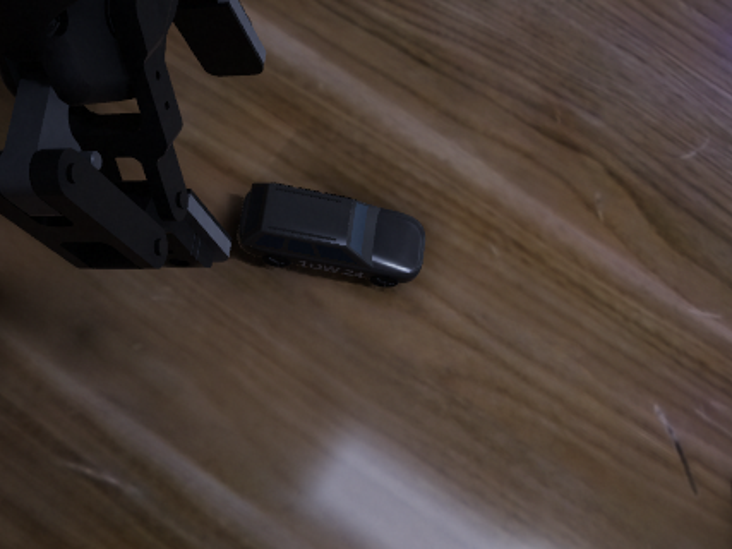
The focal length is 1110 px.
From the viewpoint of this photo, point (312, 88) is 47.4 cm away.
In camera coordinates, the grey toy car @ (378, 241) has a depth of 43.4 cm.
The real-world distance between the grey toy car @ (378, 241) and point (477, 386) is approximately 6.9 cm.
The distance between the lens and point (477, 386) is 43.6 cm.
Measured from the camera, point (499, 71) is 49.5 cm away.
